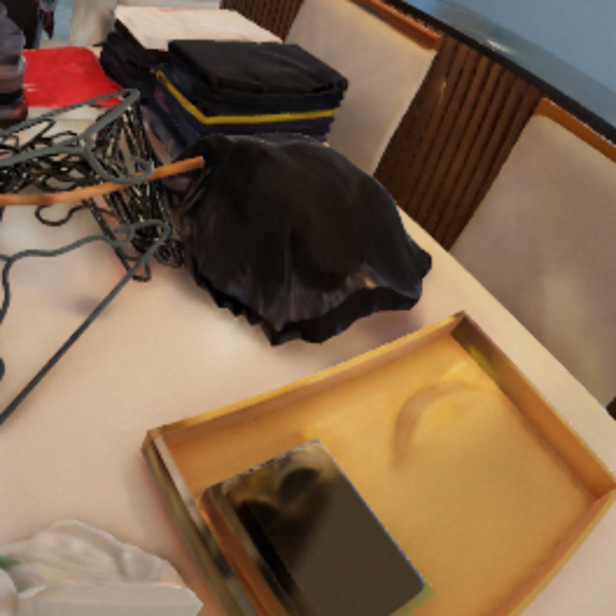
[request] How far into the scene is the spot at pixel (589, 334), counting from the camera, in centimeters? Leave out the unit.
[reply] 84.2
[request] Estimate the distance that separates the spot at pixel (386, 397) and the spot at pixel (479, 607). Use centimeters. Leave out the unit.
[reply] 25.4
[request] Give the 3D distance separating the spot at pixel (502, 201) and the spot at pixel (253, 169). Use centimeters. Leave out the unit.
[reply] 52.5
